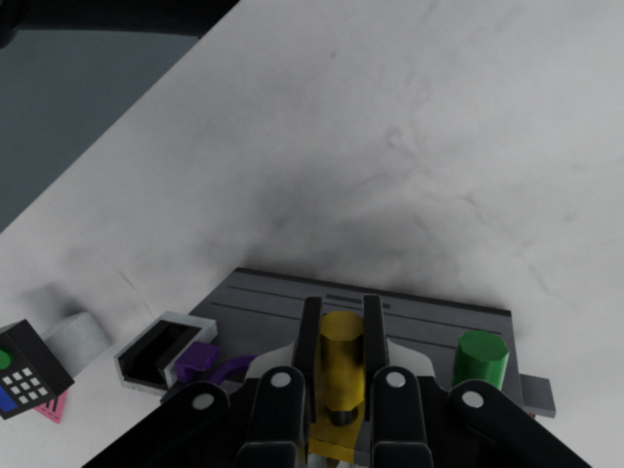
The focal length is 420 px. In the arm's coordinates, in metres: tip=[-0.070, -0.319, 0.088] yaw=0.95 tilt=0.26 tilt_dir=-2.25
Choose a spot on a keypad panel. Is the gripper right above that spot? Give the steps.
Keypad panel: pixel (10, 360)
Going straight down, the gripper lands at: (385, 227)
Error right in the image ≈ -0.221 m
Error up in the image ≈ -0.090 m
Image right, in the arm's axes = (cos(yaw), sin(yaw)) = (cos(0.95), sin(0.95)) = (0.582, 0.813)
Image up, in the arm's axes = (-sin(yaw), cos(yaw)) = (-0.813, 0.582)
Move = error right × image right + error up × image up = -0.221 × (0.582, 0.813) + (-0.090) × (-0.813, 0.582) = (-0.055, -0.232) m
Goal = tip + move = (-0.070, -0.319) + (-0.055, -0.232) = (-0.125, -0.551) m
Length of the move = √((-0.055)² + (-0.232)²) = 0.238 m
Lined up (within 0.02 m)? 0.238 ≥ 0.02, so no
